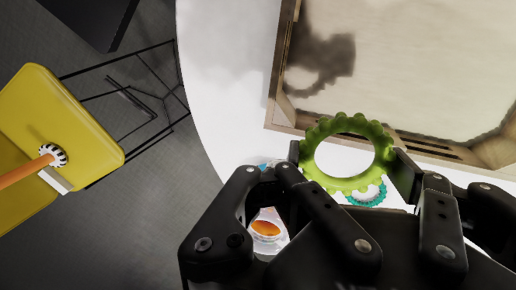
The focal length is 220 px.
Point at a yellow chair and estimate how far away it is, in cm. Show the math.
Pixel: (30, 98)
Edges: (31, 62), (99, 180)
Size in the image = √((99 − 31)² + (180 − 62)²) = 136 px
Actual size ≈ 48.2 cm
Depth = focal length × actual size ÷ size in the image = 220 × 48.2 ÷ 136 = 78.0 cm
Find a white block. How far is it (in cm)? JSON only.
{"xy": [52, 175], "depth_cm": 90.4}
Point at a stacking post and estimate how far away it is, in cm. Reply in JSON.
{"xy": [54, 153], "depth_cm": 84.1}
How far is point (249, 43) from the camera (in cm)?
28.2
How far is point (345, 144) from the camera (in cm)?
25.9
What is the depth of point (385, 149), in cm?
14.5
